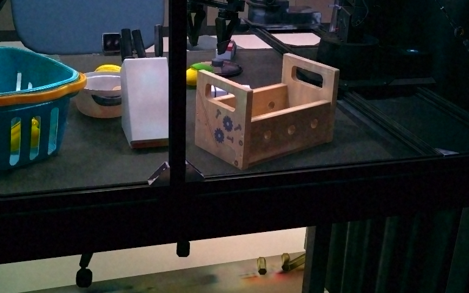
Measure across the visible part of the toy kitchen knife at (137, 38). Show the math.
True size ~ 5.0 cm
Edges: (135, 29), (142, 57)
Size in pixels = sqrt((142 - 135)**2 + (57 - 29)**2) = 29 px
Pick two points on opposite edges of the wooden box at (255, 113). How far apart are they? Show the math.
True size ~ 24.0 cm
Edges: (195, 125), (337, 97)
Size in pixels = sqrt((337 - 195)**2 + (125 - 97)**2) = 145 px
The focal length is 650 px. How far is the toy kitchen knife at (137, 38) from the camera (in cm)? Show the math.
Distance = focal length * true size / size in pixels = 650 * 5.0 / 29 = 112.1 cm
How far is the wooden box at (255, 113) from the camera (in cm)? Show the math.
Distance = focal length * true size / size in pixels = 650 * 24.0 / 145 = 107.6 cm
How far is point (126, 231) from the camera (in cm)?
93.4
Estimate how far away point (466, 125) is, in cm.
121.5
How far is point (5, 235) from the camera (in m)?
0.88
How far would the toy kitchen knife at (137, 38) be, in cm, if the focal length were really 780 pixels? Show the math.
Distance = focal length * true size / size in pixels = 780 * 5.0 / 29 = 134.5 cm
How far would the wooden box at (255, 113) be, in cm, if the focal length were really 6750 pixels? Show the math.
Distance = focal length * true size / size in pixels = 6750 * 24.0 / 145 = 1117.2 cm
